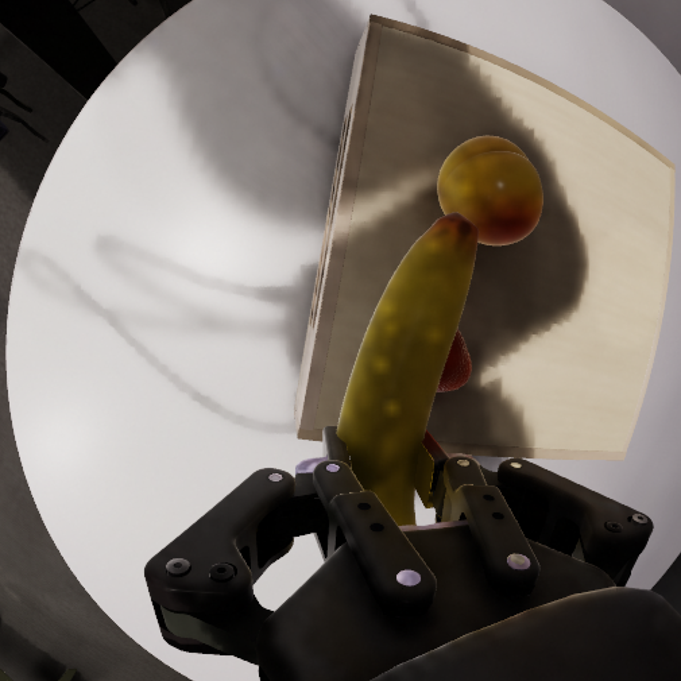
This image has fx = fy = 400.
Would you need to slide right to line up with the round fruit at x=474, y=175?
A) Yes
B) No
A
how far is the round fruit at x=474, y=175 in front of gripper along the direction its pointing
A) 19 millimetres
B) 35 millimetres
A
